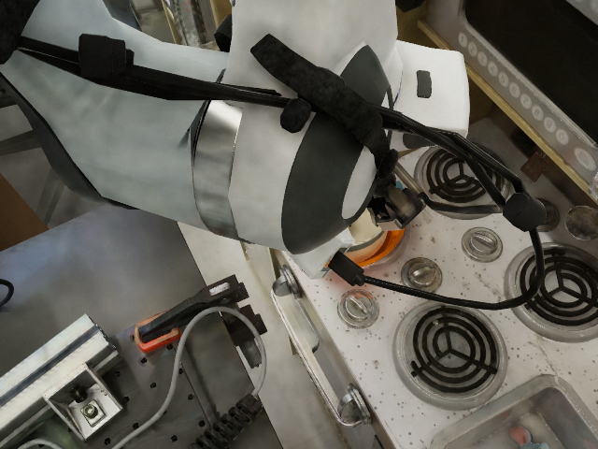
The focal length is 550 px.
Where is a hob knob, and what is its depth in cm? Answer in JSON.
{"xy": [417, 272], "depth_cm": 70.3}
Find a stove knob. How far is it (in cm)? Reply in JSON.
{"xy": [357, 306], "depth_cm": 68.6}
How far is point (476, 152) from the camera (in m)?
0.257
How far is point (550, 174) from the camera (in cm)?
78.1
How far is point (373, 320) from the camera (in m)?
0.689
